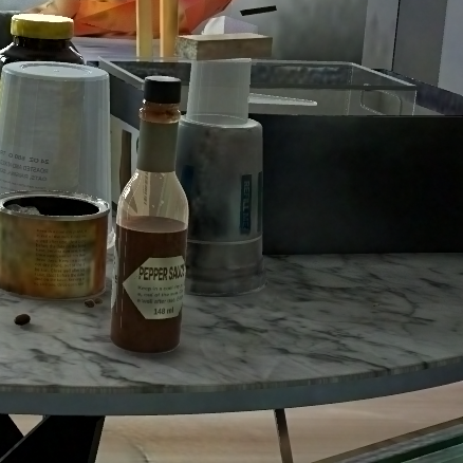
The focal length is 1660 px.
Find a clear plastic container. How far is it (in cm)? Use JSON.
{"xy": [220, 103], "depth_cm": 120.6}
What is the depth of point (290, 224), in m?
1.342
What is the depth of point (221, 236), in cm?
121.2
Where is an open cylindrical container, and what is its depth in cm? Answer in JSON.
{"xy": [63, 262], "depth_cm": 116.7}
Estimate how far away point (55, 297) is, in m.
1.171
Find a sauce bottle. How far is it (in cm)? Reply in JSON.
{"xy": [145, 240], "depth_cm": 104.7}
